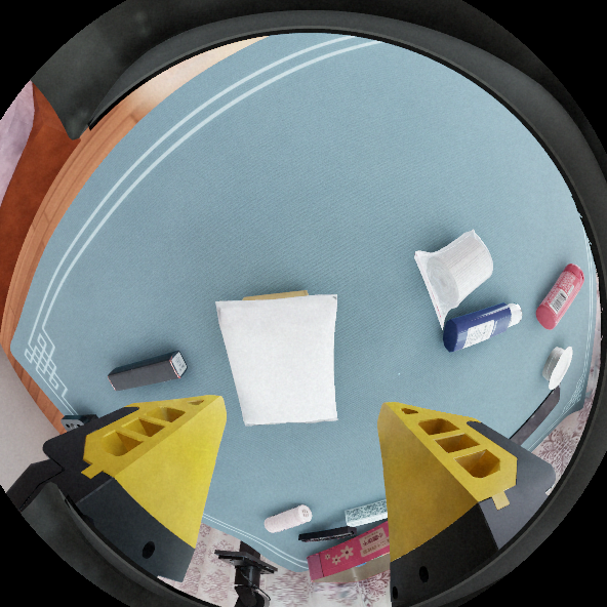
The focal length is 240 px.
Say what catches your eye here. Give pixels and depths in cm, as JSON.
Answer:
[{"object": "white bandage roll", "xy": [458, 276], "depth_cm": 12.8}, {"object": "black elongated box", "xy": [172, 370], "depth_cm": 15.4}, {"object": "black smartphone", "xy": [533, 421], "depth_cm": 24.1}, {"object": "white packet", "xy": [265, 358], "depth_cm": 10.4}, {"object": "red cylindrical container", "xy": [550, 309], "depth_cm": 15.7}, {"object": "dark blue bottle", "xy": [470, 330], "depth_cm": 15.5}]

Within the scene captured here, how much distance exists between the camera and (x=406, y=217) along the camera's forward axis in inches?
5.96

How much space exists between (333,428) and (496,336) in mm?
188

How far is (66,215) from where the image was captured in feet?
0.422

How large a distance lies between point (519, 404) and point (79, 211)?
562 millimetres

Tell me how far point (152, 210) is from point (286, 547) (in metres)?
0.544

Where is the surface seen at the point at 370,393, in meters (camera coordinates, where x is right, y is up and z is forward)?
(0.058, -0.077, 0.191)

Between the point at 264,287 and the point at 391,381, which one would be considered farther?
the point at 391,381

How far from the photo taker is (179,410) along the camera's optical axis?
0.067 m

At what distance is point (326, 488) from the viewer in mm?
230

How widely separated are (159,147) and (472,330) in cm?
27.6

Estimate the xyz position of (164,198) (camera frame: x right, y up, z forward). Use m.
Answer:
(-0.098, 0.075, 0.137)

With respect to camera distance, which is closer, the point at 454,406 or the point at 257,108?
the point at 257,108

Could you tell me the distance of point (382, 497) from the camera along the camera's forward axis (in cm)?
24.9

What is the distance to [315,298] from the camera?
0.351 feet

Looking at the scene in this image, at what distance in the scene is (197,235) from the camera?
147 mm

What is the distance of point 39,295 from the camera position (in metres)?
0.144

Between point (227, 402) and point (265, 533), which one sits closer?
point (227, 402)
